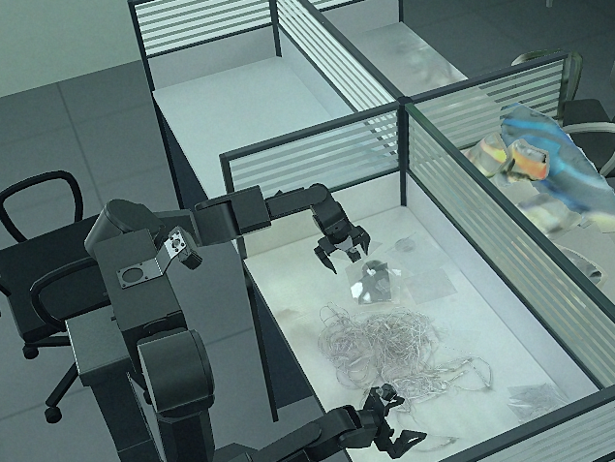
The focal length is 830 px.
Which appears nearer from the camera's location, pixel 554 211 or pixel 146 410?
pixel 554 211

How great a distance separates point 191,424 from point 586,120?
87.23 inches

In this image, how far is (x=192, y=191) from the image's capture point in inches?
133.11

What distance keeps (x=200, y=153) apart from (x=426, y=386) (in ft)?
3.949

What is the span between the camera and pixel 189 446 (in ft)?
4.877

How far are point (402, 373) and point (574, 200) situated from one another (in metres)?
0.727

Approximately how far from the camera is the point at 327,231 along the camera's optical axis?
2089 millimetres

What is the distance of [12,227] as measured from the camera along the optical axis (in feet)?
9.383

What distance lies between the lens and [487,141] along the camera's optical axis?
233.5cm

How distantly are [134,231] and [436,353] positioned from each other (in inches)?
30.91

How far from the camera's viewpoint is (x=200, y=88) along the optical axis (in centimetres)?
303.5

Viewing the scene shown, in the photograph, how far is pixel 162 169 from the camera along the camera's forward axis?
396.6 centimetres

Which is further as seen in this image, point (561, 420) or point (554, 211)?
point (554, 211)

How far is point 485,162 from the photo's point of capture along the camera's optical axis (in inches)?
90.83

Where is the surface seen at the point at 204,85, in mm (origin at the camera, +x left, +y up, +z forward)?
(375, 530, 3048)

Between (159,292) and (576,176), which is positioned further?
(576,176)

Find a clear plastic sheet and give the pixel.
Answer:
(354,267)

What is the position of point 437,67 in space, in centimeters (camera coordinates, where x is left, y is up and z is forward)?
(-46.9, 59.1, 299.7)
